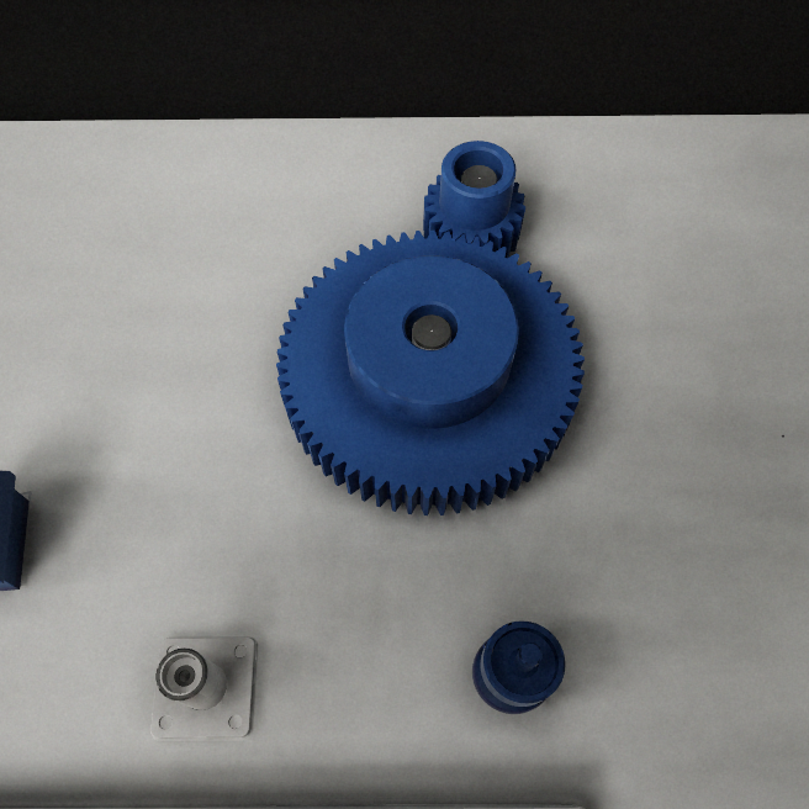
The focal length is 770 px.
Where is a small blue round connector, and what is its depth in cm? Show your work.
Location: (528, 661)
Edge pixels: (489, 638), (547, 697)
Size in pixels = √((547 − 489)² + (697 − 638)²) = 83 px
True size ≈ 1.3 cm
Depth = focal length × true size / size in pixels = 770 × 1.3 / 83 = 12.1 cm
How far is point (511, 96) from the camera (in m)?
0.21
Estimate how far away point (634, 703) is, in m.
0.14
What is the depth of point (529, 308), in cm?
16.0
